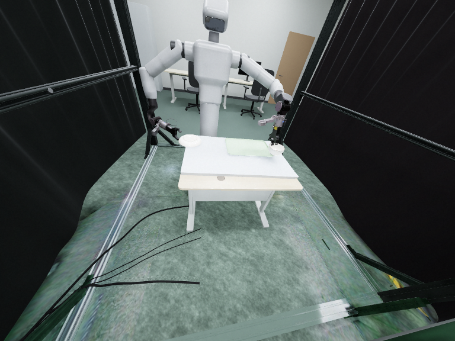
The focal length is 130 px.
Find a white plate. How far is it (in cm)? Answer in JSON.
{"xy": [190, 140], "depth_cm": 103.4}
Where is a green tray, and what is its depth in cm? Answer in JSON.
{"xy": [234, 150], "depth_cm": 107.4}
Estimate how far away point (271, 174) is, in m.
0.907
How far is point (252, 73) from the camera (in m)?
0.995
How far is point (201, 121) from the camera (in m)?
1.210
